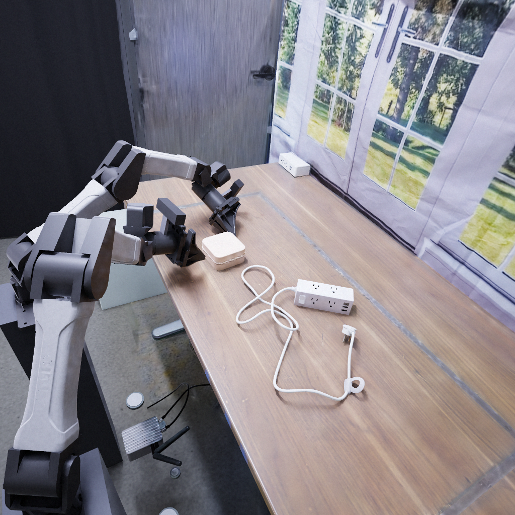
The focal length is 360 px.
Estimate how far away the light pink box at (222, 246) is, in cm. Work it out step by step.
Physical span ≈ 10.7 cm
Opposite edges: (218, 233), (229, 267)
Span in the image = √((229 − 218)² + (267 − 233)²) = 36 px
Distance = focal length × physical span / span in the image = 360 × 10.7 / 36 = 107.0 cm
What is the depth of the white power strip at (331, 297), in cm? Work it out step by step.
Physical span ≈ 14.3 cm
Opposite edges: (295, 291), (353, 302)
Span in the image = √((353 − 295)² + (302 − 291)²) = 59 px
Distance = focal length × physical span / span in the image = 360 × 14.3 / 59 = 87.3 cm
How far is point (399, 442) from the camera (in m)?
0.666
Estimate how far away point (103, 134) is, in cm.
226.0
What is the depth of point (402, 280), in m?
1.027
